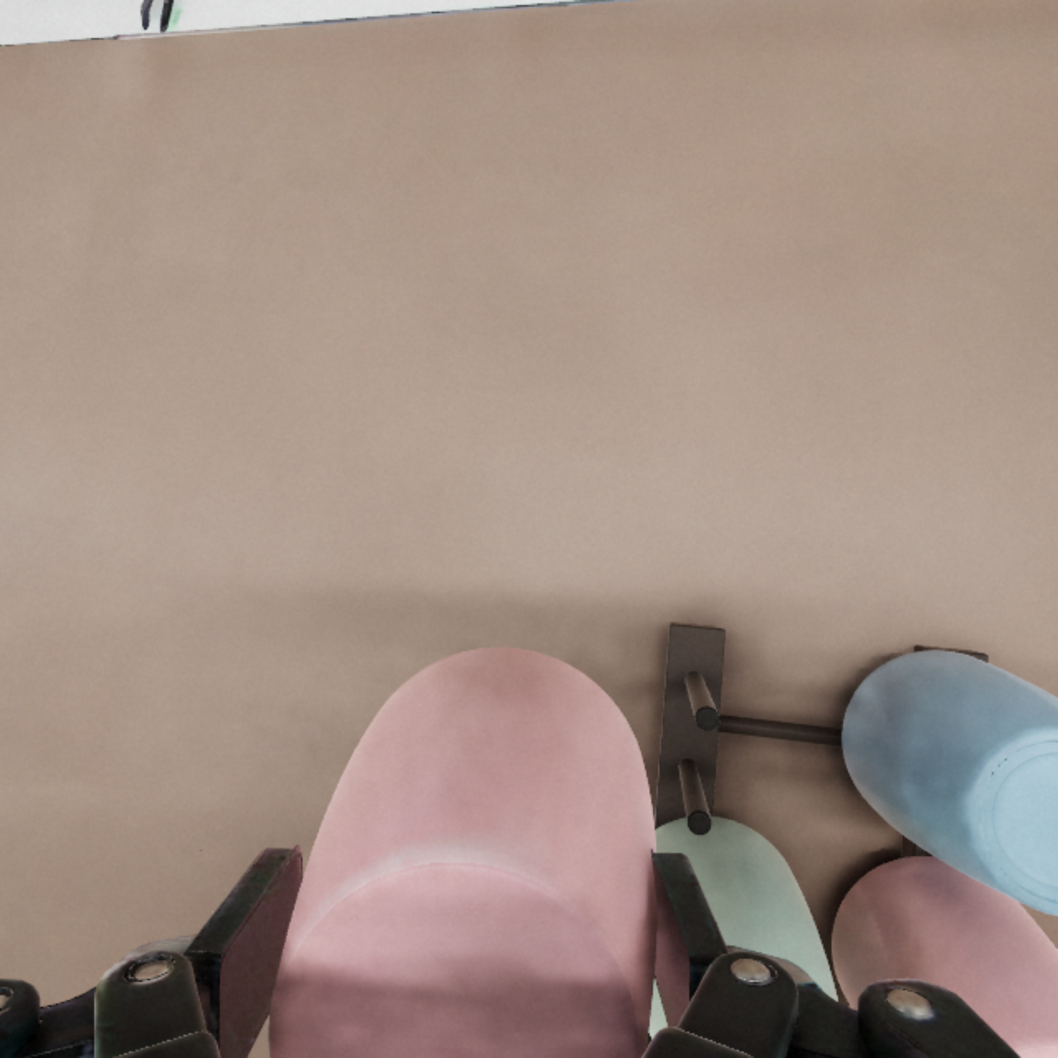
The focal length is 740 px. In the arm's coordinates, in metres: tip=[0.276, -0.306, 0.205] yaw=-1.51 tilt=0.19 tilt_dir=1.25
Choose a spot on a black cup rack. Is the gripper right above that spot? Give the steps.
Black cup rack: at (688, 647)
Going straight down, the gripper lands at: (584, 707)
Offset right in the picture ≈ 0.049 m
Offset up in the picture ≈ 0.031 m
Picture right, in the arm's axes = (cos(yaw), sin(yaw)) = (cos(-1.51), sin(-1.51)) = (0.061, -0.998)
Picture up, in the arm's axes = (-sin(yaw), cos(yaw)) = (0.998, 0.061)
Move = offset right × picture right + offset up × picture up = 0.049 × (0.061, -0.998) + 0.031 × (0.998, 0.061) = (0.034, -0.047) m
Target = tip + move = (0.276, -0.306) + (0.034, -0.047) = (0.310, -0.353) m
Distance to move = √(0.034² + (-0.047)²) = 0.058 m
Lined up (within 0.02 m)? 0.058 ≥ 0.02, so no
